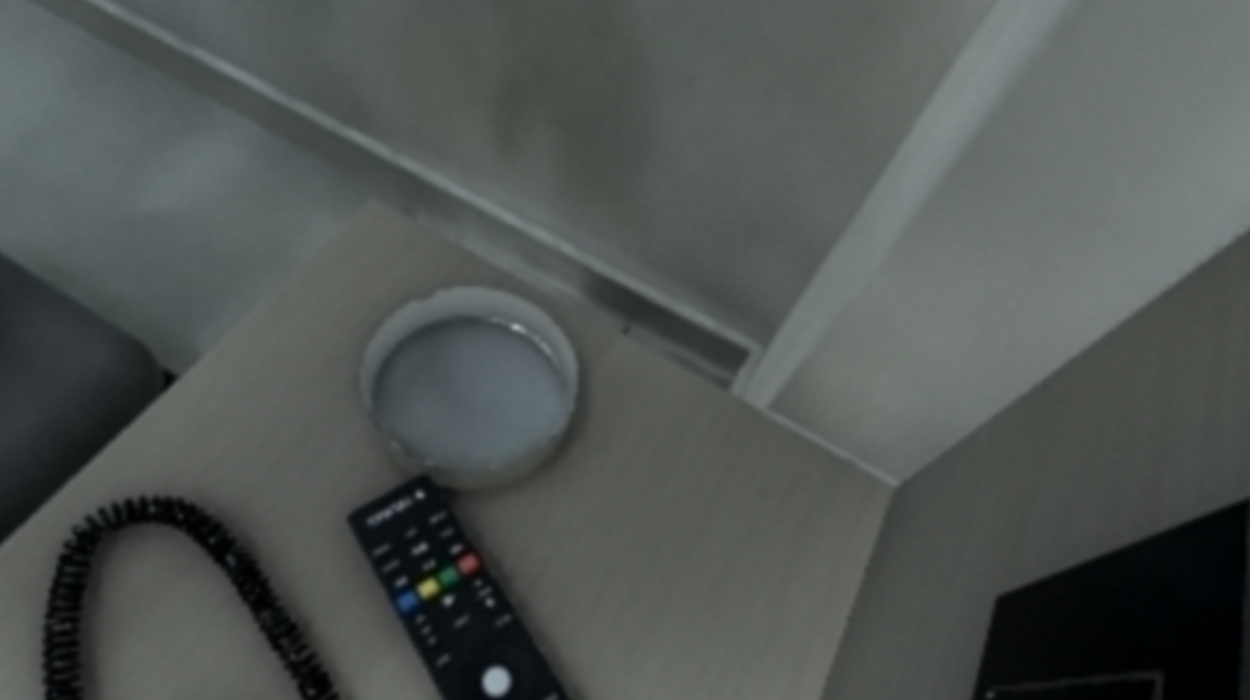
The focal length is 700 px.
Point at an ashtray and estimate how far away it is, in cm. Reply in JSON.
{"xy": [428, 379], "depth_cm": 40.4}
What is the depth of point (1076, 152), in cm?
23.4
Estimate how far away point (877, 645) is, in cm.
31.5
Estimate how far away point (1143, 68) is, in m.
0.208
